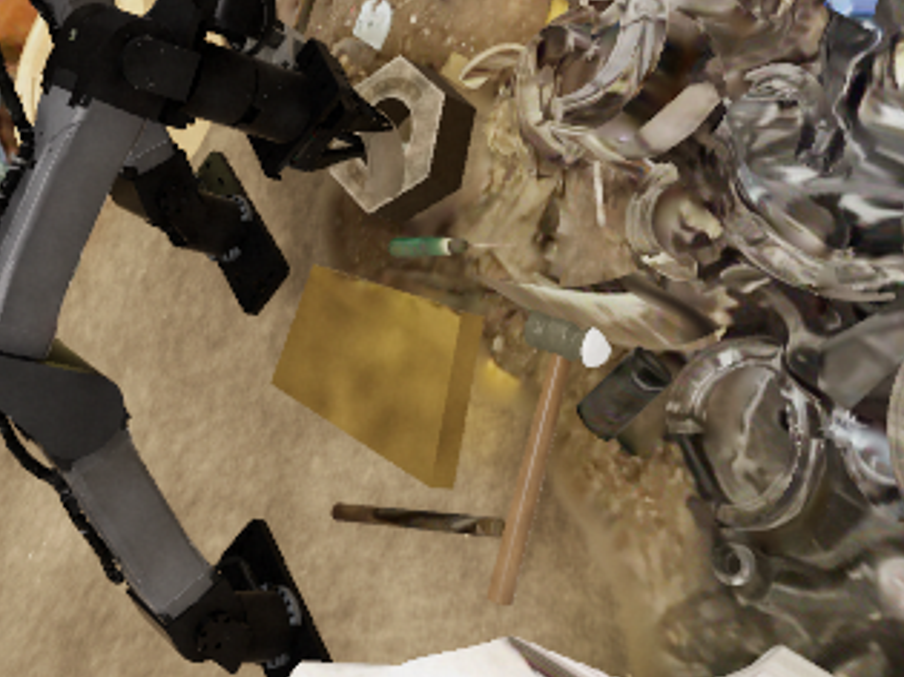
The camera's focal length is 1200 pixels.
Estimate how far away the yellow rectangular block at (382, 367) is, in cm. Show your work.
True size: about 13.8 cm
Opposite edges: (359, 441), (407, 292)
Apparent size = sqrt((407 - 359)^2 + (441 - 292)^2) = 157 px
Depth = focal length * true size / apparent size = 1200 * 13.8 / 157 = 105.5 cm
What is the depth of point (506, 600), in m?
0.939
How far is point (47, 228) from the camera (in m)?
0.800
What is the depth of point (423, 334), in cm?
103.4
